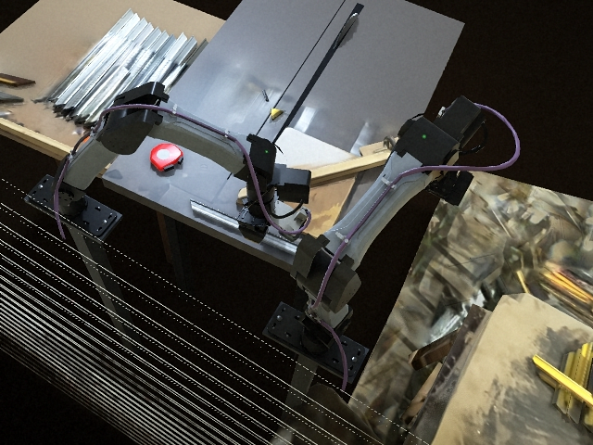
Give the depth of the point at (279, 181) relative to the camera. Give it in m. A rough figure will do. ~1.2 m.
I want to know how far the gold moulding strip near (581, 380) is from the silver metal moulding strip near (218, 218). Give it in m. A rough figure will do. ~0.9 m.
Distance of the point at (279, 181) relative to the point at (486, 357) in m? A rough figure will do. ~0.6 m.
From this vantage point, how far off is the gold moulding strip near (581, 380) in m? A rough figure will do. ~1.4 m.
